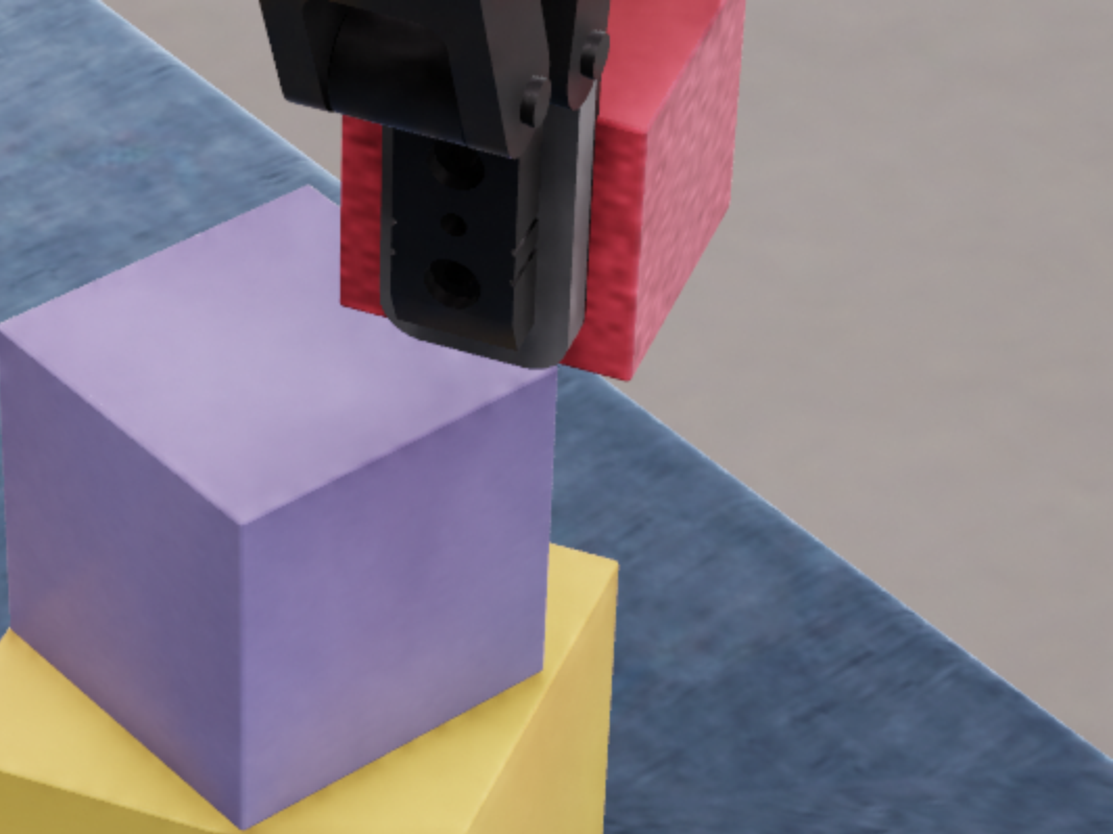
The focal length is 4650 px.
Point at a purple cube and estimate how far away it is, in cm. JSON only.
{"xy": [330, 462], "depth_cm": 55.6}
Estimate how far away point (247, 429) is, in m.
0.56
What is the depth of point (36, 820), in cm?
59.0
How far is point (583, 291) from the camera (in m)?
0.50
